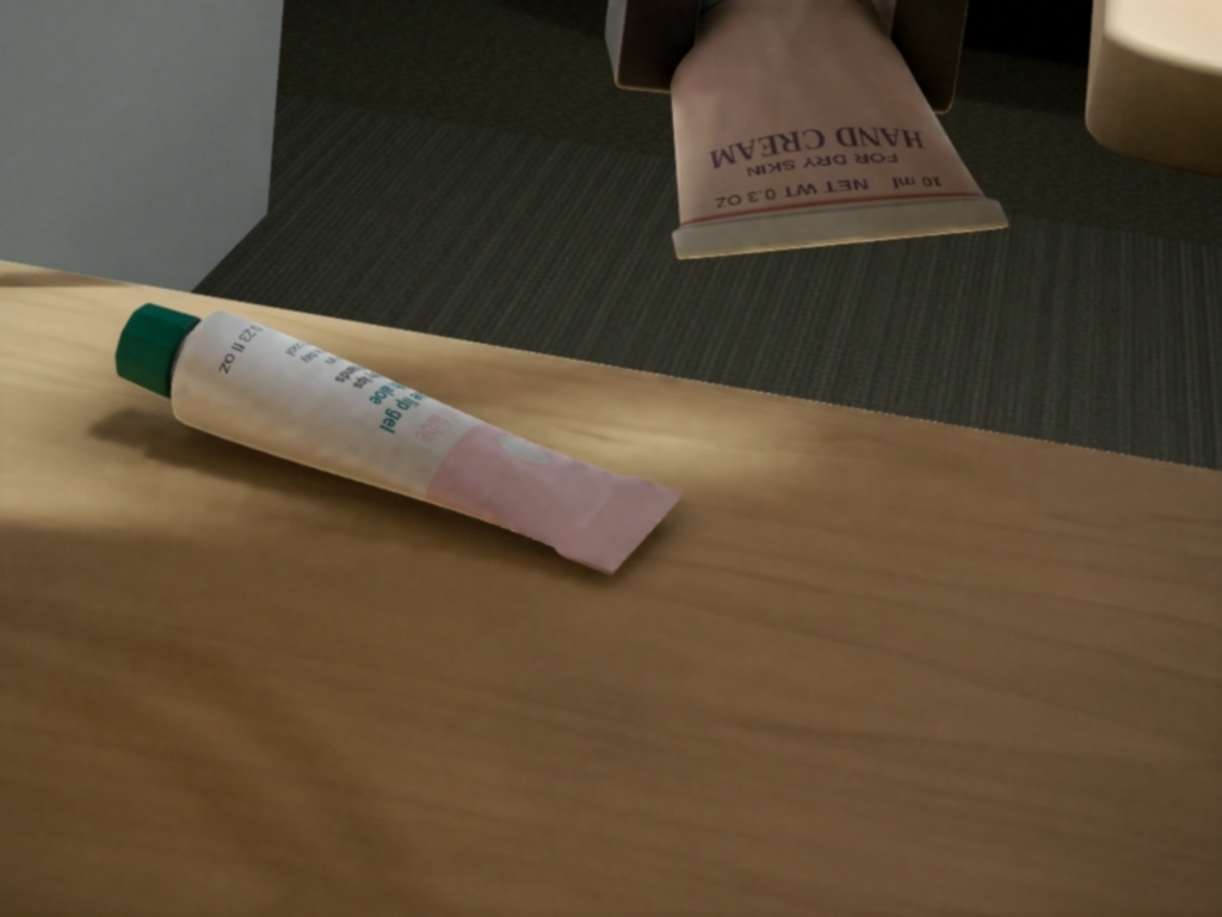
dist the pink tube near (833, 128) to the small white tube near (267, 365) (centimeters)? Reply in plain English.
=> Looks like 11.2 centimeters.
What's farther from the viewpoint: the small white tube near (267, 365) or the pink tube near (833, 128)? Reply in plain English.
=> The small white tube is deeper.
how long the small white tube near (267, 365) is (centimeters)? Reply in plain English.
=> I'd say 7.2 centimeters.
